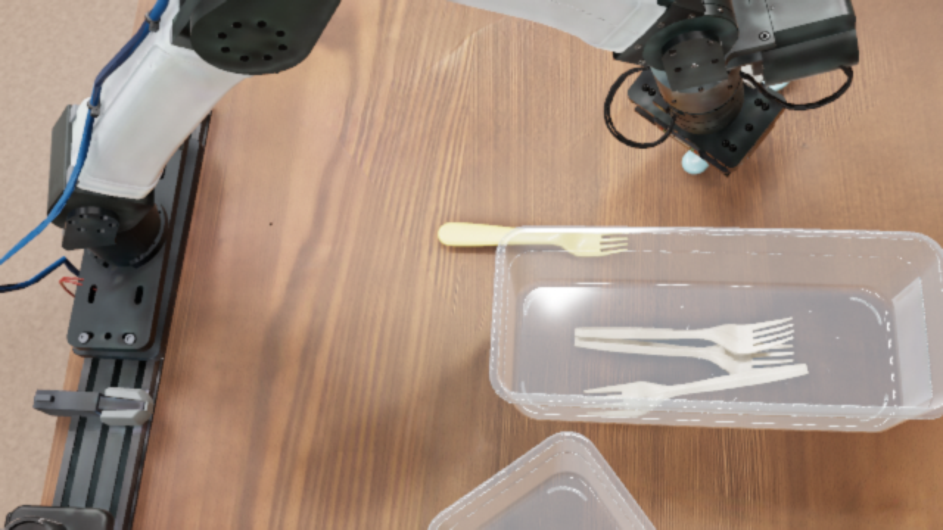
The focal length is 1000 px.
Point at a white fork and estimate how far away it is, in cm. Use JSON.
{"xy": [632, 389], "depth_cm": 77.9}
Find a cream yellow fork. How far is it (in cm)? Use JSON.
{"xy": [456, 230], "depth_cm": 83.8}
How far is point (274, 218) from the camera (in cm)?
86.8
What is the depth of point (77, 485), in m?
0.786
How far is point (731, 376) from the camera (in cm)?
75.7
